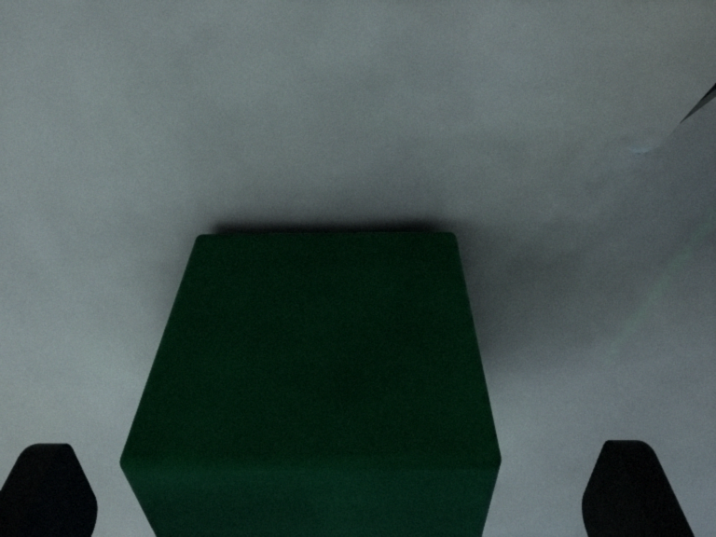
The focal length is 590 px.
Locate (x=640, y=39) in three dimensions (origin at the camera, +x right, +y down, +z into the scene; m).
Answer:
(0.043, -0.035, 0.090)

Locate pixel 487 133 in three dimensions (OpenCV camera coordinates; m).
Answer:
(0.023, -0.024, 0.104)

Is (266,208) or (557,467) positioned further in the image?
(557,467)

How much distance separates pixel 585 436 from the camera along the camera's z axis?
0.158 metres

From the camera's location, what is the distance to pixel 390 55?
9.6 centimetres

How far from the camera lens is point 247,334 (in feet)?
0.305

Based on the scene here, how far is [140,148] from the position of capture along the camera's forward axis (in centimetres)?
10.7

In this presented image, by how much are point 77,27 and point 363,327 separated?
6.6 centimetres

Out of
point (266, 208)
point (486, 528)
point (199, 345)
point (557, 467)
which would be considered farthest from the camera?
point (486, 528)

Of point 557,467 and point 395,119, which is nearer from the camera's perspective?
point 395,119

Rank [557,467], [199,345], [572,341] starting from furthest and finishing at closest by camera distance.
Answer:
[557,467]
[572,341]
[199,345]

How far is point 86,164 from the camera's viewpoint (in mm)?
109

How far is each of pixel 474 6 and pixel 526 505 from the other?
0.481ft

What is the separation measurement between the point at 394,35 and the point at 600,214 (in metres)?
0.054

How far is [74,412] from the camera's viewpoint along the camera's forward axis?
0.499ft

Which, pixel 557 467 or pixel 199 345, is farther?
pixel 557 467

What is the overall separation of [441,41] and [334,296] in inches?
1.75

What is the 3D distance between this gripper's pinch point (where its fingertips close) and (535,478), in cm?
8.7

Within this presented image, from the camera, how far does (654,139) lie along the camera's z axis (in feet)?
0.336

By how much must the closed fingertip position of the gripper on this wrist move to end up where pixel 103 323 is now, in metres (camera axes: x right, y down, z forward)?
(-0.054, -0.014, 0.022)

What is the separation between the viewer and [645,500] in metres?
0.084

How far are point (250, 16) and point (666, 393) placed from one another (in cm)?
13.0

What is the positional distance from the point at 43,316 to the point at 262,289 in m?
0.062

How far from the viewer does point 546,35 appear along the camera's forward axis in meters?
0.092

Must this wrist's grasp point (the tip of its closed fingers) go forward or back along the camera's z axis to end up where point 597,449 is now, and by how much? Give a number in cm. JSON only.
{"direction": "forward", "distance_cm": 5.1}

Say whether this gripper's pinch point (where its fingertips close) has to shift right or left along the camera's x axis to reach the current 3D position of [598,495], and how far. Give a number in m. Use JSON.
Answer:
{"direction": "right", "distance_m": 0.043}

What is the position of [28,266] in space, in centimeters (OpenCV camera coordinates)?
(-6.8, 0.0, 12.3)
